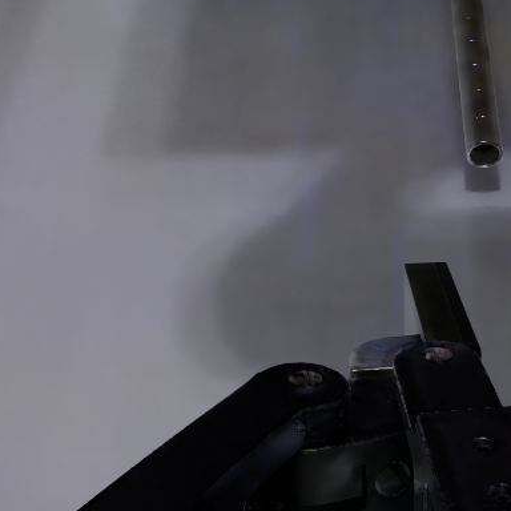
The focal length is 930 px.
The left/right displacement of the surface at <505, 373> relative to the tool tip is 7.3 cm right.
The forward distance from the fingertips along the tool axis to the surface at <505, 373> is 29.5 cm.
The fingertips would draw level with the surface at <91, 381> after a forward move of 31.2 cm.
Lining my fingers up with the surface at <91, 381> takes a sideways move of 15.6 cm left.
In this camera frame, the fingers aim at the surface at <91, 381> once they move down.
